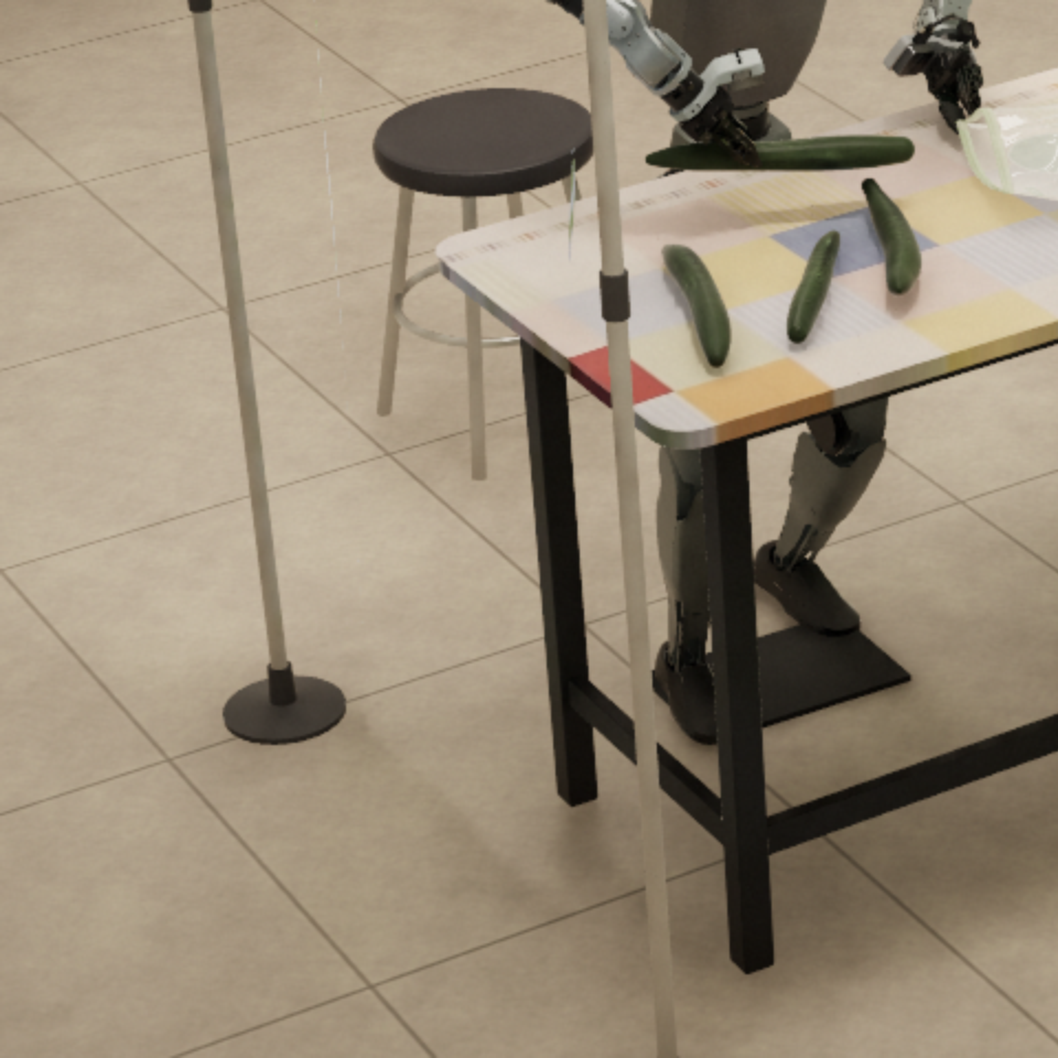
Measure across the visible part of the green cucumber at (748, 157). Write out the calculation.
Real size ≈ 30.9 cm
Edges: (648, 163), (914, 148)
Size in the image = sqrt((914 - 648)^2 + (163 - 148)^2) = 266 px
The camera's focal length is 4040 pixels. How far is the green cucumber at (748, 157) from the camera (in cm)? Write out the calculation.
Distance = focal length * real size / size in the image = 4040 * 30.9 / 266 = 469.3 cm
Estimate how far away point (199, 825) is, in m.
5.010
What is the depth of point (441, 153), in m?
5.652
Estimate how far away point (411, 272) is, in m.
6.411
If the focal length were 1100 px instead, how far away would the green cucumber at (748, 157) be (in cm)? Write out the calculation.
Distance = focal length * real size / size in the image = 1100 * 30.9 / 266 = 127.8 cm
